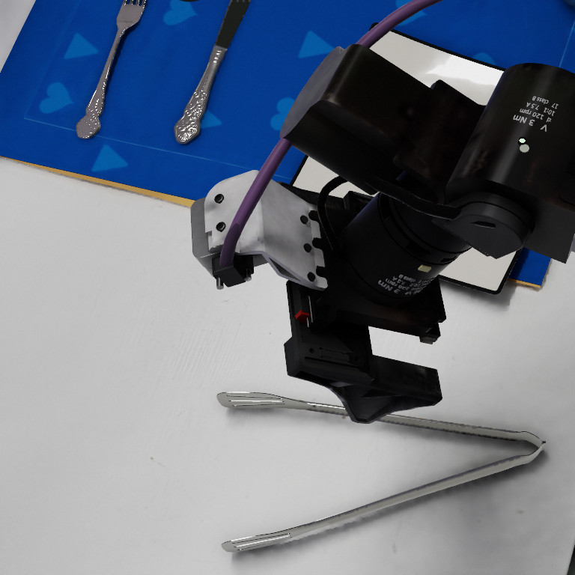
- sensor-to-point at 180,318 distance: 106 cm
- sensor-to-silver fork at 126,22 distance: 119 cm
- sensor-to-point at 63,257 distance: 111 cm
